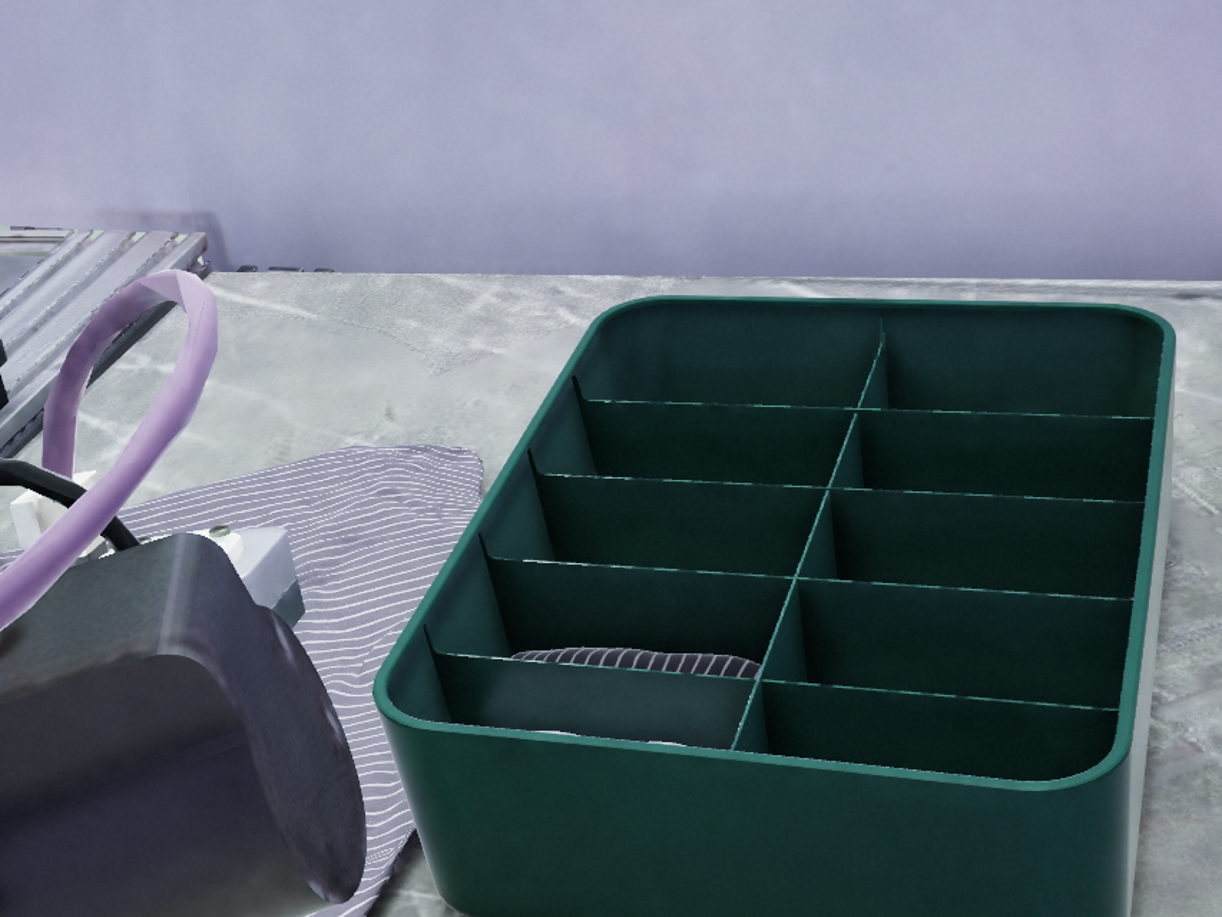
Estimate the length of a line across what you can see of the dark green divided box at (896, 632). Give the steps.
Real size ≈ 24.6 cm
Opposite edges: (429, 586), (1155, 658)
Apparent size = √((1155 - 429)² + (658 - 586)²) = 730 px
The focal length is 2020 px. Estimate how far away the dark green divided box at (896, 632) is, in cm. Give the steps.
Depth = focal length × real size / apparent size = 2020 × 24.6 / 730 = 68.1 cm
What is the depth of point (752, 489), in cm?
76.1
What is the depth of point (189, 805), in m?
0.345
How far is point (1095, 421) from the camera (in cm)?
76.7
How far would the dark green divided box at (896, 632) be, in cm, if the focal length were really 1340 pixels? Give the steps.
Depth = focal length × real size / apparent size = 1340 × 24.6 / 730 = 45.2 cm
